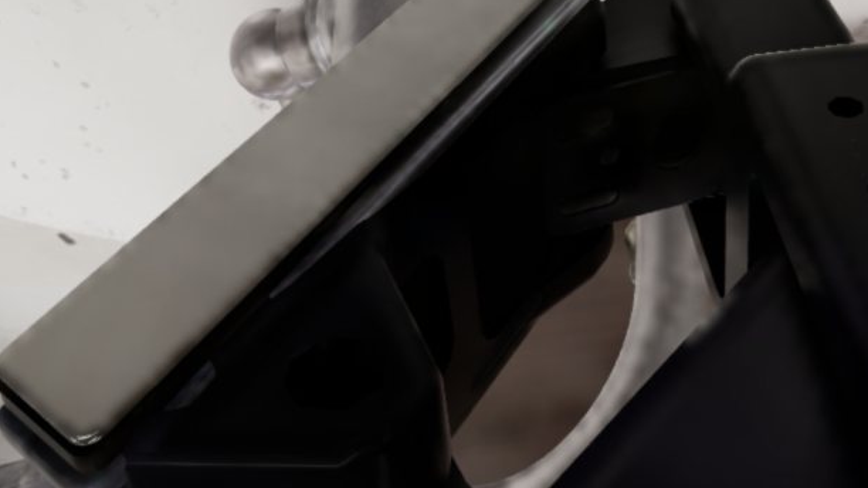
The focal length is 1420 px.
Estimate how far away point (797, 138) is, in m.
0.094
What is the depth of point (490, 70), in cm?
10.8
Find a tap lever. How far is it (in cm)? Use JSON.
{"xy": [278, 50], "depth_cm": 37.5}
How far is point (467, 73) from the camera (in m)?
0.104
